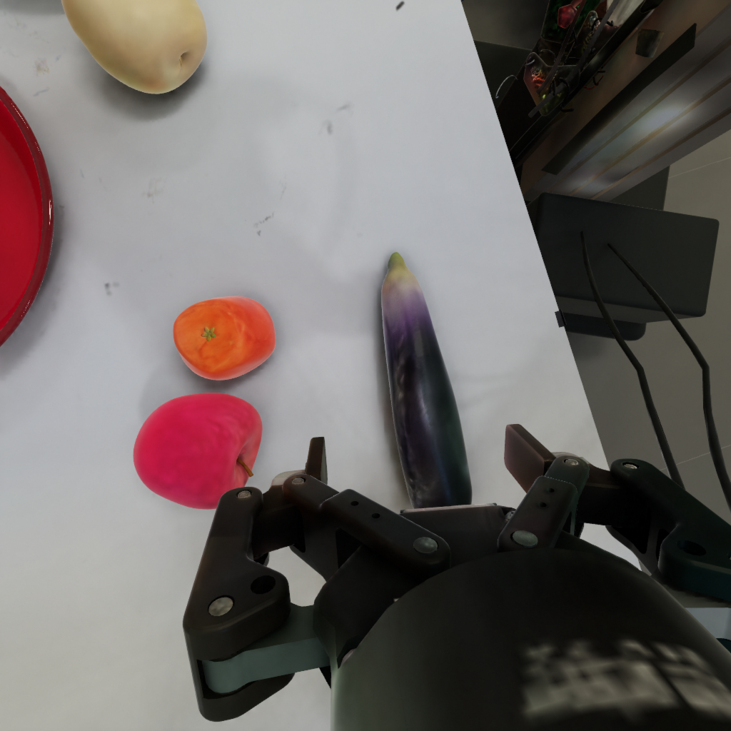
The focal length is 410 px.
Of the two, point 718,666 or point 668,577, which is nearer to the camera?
point 718,666

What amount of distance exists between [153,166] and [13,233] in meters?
0.11

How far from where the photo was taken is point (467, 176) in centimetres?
31.3

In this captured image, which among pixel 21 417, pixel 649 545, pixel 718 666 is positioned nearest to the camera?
pixel 718 666

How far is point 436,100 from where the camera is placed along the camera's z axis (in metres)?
0.31

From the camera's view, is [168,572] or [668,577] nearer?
[668,577]

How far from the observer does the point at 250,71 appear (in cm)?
30.4

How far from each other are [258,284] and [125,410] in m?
0.14

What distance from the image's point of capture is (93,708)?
1.020ft

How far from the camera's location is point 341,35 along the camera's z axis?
30.7 cm

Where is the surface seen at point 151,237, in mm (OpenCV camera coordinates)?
(-160, -96, 304)

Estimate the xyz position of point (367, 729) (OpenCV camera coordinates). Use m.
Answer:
(0.000, 0.053, 0.059)

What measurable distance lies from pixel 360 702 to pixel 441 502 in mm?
228

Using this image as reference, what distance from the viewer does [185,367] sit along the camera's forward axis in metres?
0.31

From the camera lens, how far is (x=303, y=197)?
1.012 ft

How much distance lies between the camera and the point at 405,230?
0.31 m

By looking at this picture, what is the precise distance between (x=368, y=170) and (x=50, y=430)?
12.16 inches
